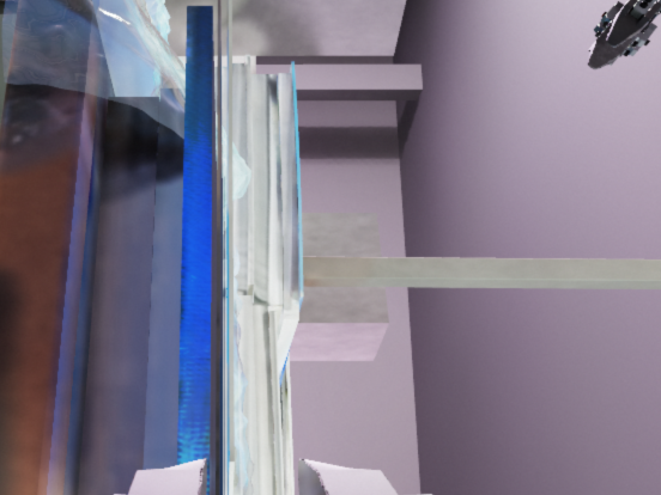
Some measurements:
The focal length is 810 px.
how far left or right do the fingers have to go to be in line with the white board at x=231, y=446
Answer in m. left by 0.005
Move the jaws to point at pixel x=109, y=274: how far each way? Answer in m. left by 0.065; up by 0.037
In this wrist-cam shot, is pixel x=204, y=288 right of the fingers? no
